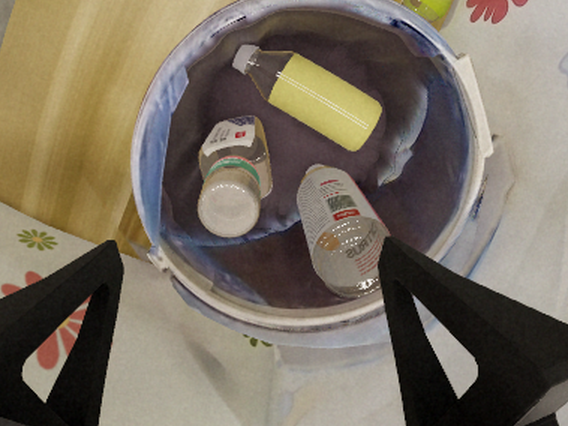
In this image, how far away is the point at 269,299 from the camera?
0.982 ft

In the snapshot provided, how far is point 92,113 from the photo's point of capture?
1.480 ft

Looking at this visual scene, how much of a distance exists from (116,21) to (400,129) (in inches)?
15.37

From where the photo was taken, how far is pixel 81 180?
1.625 ft

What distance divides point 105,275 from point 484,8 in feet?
1.551

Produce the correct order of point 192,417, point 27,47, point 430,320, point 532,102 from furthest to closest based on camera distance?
point 27,47, point 192,417, point 430,320, point 532,102

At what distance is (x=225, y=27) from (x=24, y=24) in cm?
42.9

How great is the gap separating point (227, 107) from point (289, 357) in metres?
0.327

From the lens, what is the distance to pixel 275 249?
0.357m

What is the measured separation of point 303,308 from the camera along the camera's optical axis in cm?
29.7

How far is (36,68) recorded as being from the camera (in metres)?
0.409

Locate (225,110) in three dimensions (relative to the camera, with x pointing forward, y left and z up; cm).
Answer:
(37.2, 6.2, 11.0)

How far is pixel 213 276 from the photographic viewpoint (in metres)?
0.277

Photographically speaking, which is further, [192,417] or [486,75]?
[192,417]

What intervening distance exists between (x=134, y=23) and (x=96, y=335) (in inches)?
17.60

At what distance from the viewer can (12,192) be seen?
1.614ft

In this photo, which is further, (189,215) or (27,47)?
(27,47)

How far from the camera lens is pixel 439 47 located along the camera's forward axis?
0.199 meters

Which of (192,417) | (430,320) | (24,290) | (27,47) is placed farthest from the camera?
(27,47)

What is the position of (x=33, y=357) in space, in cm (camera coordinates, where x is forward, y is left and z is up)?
(30.3, 26.4, -16.7)

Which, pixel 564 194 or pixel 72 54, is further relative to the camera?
pixel 72 54

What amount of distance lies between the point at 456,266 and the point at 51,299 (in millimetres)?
297

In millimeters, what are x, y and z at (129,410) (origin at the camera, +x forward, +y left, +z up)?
(330, 161, -222)
